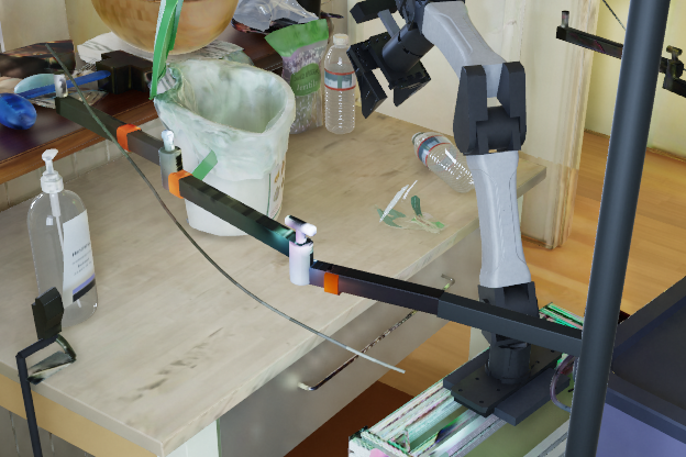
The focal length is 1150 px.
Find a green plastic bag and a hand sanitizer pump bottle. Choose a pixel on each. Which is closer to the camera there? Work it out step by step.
Green plastic bag: pixel (305, 69), depth ≈ 224.3 cm
Hand sanitizer pump bottle: pixel (53, 244), depth ≈ 160.6 cm
Comparison: 160.6 < 224.3
Answer: hand sanitizer pump bottle
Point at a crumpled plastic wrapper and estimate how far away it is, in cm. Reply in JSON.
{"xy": [416, 214], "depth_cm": 200.5}
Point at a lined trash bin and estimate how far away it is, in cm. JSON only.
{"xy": [206, 92], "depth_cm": 197.7}
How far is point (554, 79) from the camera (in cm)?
350.5
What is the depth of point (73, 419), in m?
1.743
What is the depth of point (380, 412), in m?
2.589
